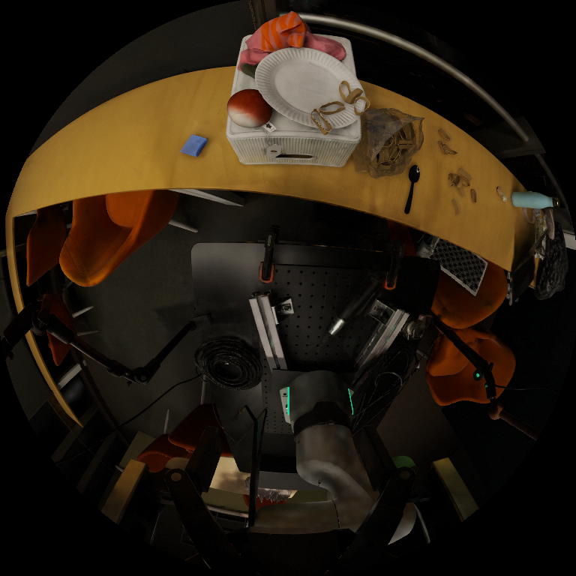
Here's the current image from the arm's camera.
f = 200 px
Input: Does the spot at 273,340 appear on the left or right relative to the tool tip?
Output: left
Input: Tell me how to nudge the arm so it's aiming right at the spot at 305,455.
Output: right by 28 mm; down by 198 mm
Input: Along the approach direction, how far is the spot at 330,352 past the fingertips?
Output: 349 mm
Input: How far apart sideways are the gripper tips and the spot at 330,352, and in what direction?
Output: right by 101 mm
Input: How far past the fingertips, in the pointing direction, is the spot at 273,340?
Output: 298 mm
